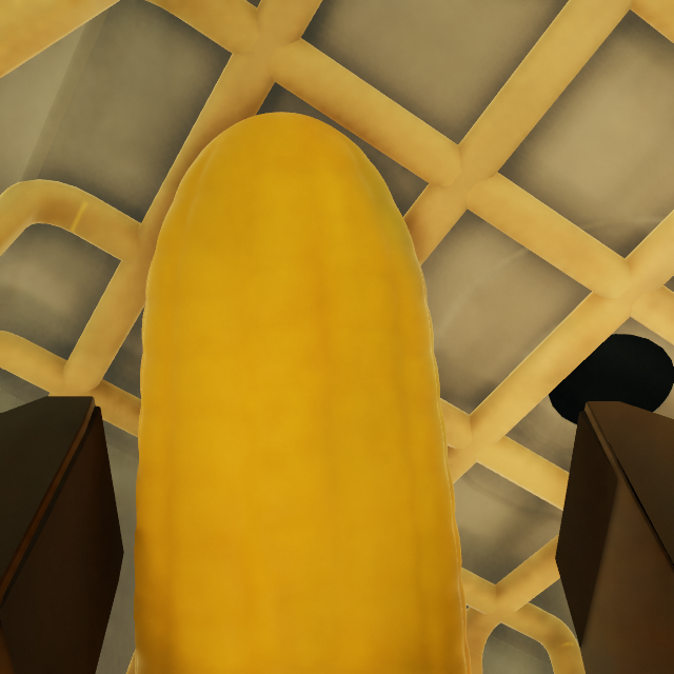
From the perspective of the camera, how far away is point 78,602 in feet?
0.225

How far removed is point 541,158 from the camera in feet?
0.293

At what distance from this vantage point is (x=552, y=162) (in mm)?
90

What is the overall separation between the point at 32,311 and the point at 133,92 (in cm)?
3.7

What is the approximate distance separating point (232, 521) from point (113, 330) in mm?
43

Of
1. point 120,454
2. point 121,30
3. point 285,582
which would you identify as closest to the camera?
point 285,582

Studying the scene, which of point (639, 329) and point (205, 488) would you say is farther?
point (639, 329)

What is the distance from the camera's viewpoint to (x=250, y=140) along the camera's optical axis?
72 mm

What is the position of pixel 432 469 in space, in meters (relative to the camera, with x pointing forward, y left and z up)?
(0.069, -0.009, -0.012)

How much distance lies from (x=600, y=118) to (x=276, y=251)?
45 millimetres

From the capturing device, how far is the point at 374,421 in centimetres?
6.4

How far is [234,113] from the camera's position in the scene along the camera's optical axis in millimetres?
80

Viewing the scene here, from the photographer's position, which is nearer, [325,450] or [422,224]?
[325,450]

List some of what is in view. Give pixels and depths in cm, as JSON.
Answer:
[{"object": "yellow dish rack", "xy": [542, 80], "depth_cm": 7.6}]

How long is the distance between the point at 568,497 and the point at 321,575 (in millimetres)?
33

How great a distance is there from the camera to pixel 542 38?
0.245 feet

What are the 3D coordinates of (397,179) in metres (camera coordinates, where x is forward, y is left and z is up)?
(0.092, -0.007, 0.019)

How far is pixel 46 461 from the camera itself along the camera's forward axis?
0.066 metres
